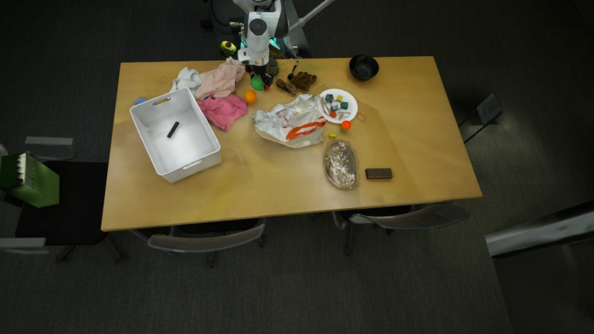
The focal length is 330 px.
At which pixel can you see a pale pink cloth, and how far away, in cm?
(231, 71), 170.0 cm

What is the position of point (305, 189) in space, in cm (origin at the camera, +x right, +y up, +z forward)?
(4.3, -11.1, 157.1)

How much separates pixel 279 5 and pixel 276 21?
6.9 centimetres

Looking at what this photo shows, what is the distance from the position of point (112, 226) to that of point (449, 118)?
179.4cm

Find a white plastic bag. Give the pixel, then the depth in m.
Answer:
[301,125], 1.574 m

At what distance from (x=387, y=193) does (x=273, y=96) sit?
2.580ft

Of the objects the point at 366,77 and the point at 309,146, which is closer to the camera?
the point at 309,146

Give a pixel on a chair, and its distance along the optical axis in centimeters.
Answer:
[36,229], 168.5 centimeters

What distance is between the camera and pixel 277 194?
1.546 m

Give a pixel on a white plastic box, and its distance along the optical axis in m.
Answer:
(177, 163), 1.552 m

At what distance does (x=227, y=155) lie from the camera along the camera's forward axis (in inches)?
62.96

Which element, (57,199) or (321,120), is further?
(57,199)

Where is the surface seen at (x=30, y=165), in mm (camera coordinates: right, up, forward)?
(-1276, 7, 1557)

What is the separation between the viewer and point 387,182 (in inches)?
64.34

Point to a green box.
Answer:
(28, 173)

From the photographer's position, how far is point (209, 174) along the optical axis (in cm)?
155.1

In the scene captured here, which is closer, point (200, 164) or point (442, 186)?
point (200, 164)

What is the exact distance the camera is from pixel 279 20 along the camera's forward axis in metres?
1.302

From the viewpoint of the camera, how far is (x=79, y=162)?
6.087ft

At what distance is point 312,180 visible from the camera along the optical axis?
62.78 inches

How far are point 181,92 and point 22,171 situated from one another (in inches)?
31.90

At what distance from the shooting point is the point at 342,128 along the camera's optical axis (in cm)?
169.4
